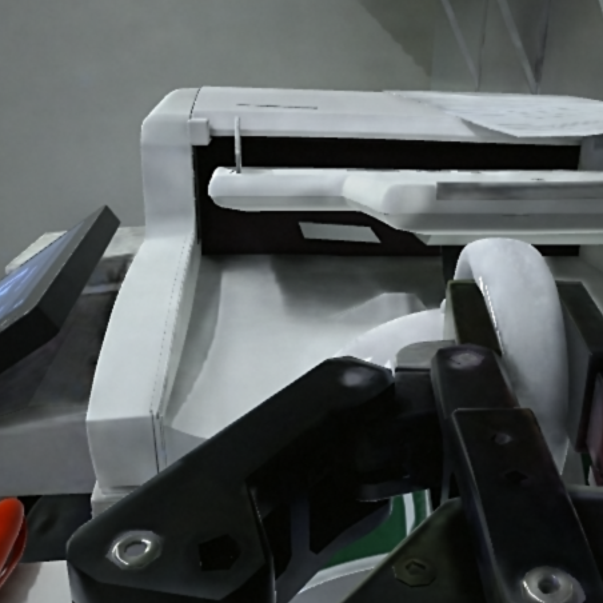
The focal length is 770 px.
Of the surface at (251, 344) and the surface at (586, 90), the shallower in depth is the surface at (251, 344).
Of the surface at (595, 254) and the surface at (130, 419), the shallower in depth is the surface at (130, 419).
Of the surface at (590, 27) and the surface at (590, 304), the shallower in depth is the surface at (590, 304).
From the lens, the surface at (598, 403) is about 13 cm away.
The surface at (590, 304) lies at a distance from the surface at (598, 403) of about 3 cm.
